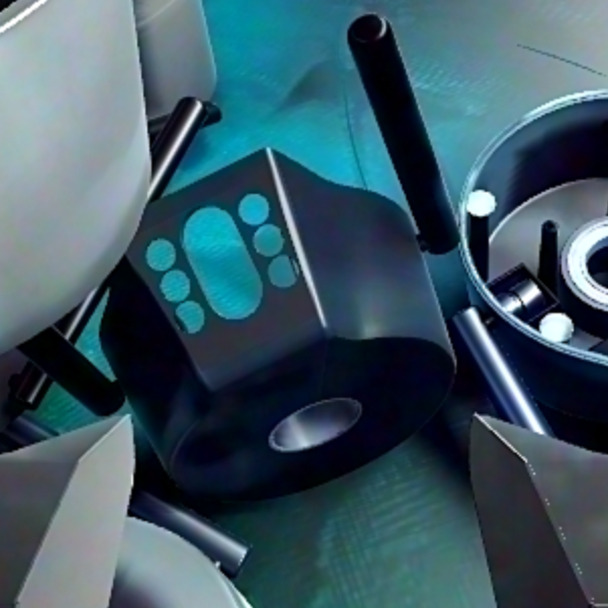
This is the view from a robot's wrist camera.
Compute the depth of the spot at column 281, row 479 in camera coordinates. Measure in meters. 0.503 meters.
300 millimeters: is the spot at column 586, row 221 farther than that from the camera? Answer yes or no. Yes.
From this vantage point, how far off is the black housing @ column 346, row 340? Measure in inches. 17.0 inches.
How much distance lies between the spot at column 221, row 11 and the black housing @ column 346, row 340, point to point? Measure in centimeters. 28.1 centimeters.
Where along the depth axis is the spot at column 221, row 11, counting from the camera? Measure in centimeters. 66.4 centimeters.
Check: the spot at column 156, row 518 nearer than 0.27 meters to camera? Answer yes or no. No.
